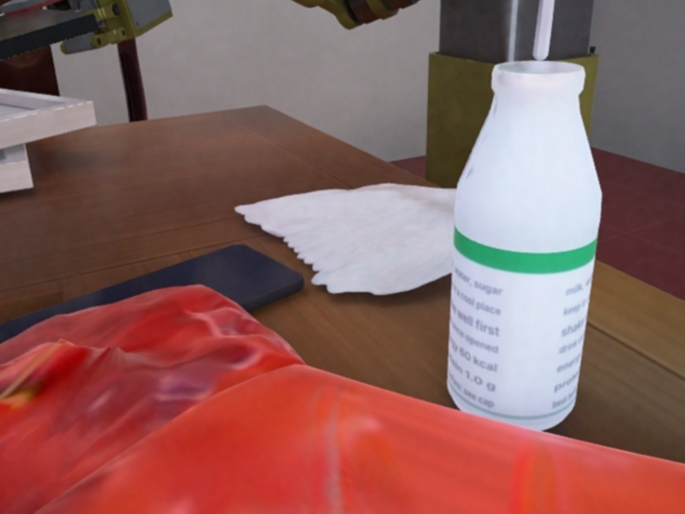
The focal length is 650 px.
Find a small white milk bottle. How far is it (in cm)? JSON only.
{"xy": [547, 238], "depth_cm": 22.1}
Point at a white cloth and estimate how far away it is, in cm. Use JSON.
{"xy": [338, 235], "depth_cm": 42.3}
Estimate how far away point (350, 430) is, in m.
0.19
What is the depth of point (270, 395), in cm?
20.7
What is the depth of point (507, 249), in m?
0.23
